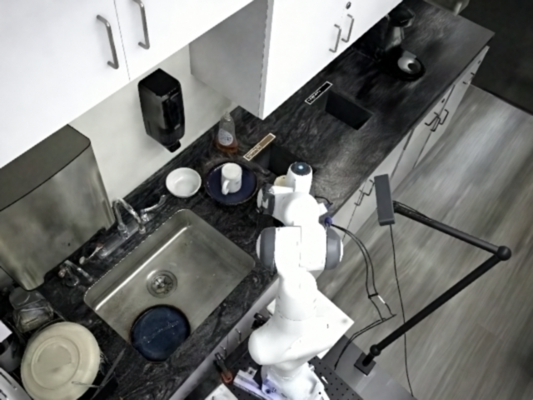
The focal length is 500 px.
The wall cupboard door near x=291, y=59 is at a depth of 1.61 m.
The white bowl near x=186, y=179 is approximately 0.14 m in width.
Between the white bowl near x=186, y=179 and the coffee machine, the greater distance from the camera belongs to the coffee machine.
